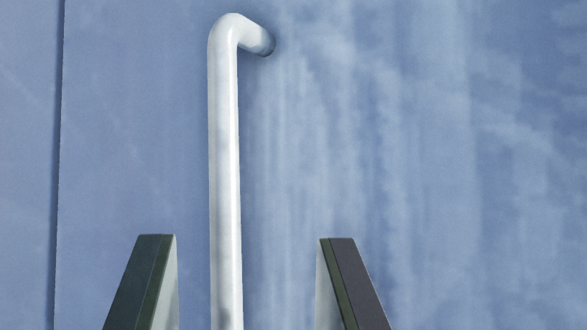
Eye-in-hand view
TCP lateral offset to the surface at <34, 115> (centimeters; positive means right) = -7.6
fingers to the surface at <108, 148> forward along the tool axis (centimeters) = 7.5
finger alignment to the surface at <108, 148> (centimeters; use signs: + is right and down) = (-4.5, -0.3)
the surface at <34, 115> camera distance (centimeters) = 19.6
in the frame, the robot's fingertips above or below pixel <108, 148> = below
